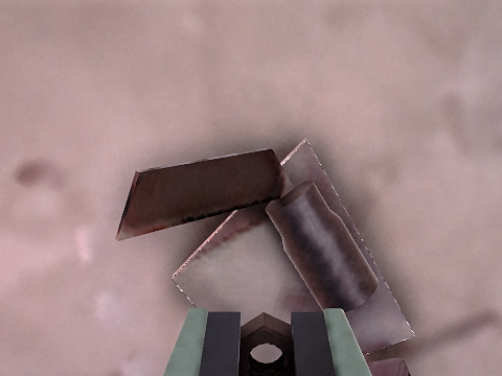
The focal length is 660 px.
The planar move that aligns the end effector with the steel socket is 1.3cm to the right and 1.0cm up.
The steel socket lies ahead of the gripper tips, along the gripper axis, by 4.6cm.
